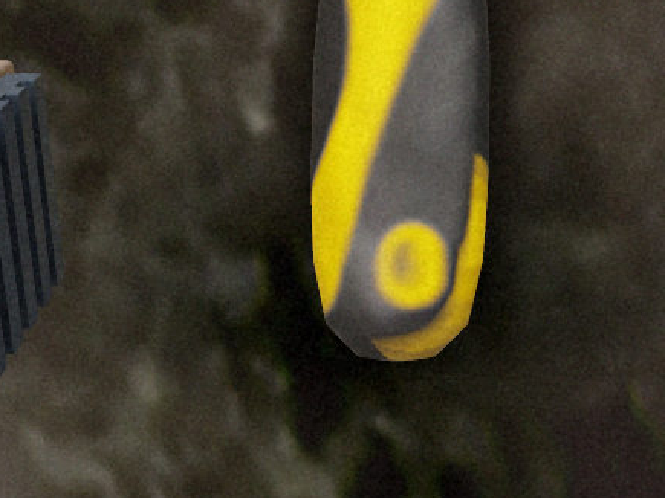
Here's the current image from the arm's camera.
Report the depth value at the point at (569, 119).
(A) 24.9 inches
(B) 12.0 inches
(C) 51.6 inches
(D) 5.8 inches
(D)
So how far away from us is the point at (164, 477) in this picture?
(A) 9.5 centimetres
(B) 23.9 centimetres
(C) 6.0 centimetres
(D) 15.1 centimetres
(D)
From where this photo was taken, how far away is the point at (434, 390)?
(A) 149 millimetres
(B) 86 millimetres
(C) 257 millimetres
(A)
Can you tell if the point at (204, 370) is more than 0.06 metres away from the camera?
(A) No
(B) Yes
(B)
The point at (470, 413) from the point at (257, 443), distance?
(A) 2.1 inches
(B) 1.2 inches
(B)
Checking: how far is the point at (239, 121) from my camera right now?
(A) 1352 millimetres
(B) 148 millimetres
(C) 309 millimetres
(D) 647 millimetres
(B)
